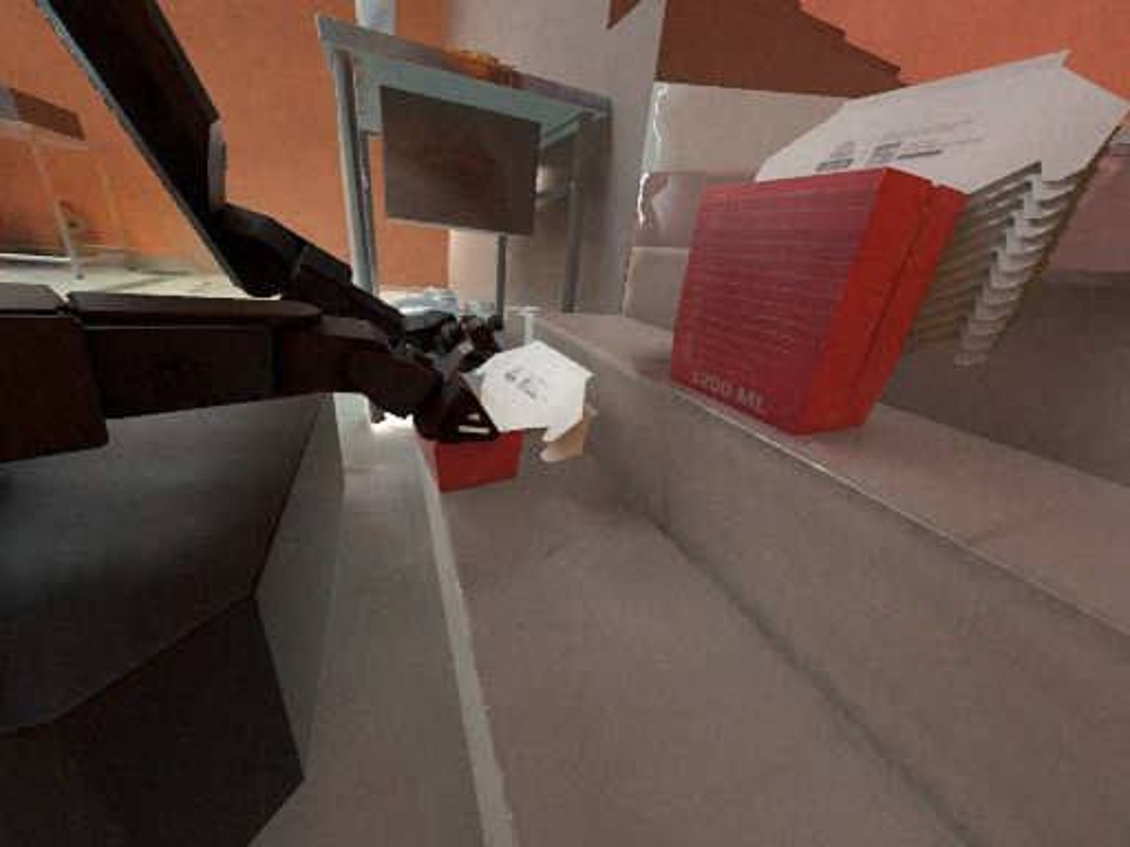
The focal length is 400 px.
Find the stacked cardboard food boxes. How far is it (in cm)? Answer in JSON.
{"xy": [729, 245], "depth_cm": 39.1}
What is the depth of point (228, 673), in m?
0.255
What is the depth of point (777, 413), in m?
0.364
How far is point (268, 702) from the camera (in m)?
0.288
